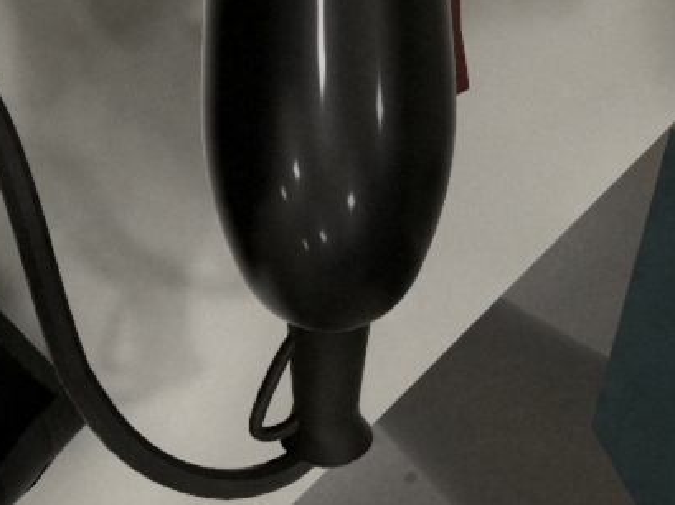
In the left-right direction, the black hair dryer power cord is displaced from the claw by 0.032 meters to the left.
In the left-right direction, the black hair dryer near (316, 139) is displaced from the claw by 0.011 meters to the right.
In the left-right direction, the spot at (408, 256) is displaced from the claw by 0.027 meters to the right.
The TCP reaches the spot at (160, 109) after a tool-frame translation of 0.020 meters to the left, 0.030 meters down and 0.140 meters forward.
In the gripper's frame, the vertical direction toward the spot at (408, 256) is down.
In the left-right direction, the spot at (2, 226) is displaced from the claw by 0.058 meters to the left.
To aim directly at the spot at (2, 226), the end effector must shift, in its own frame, down.
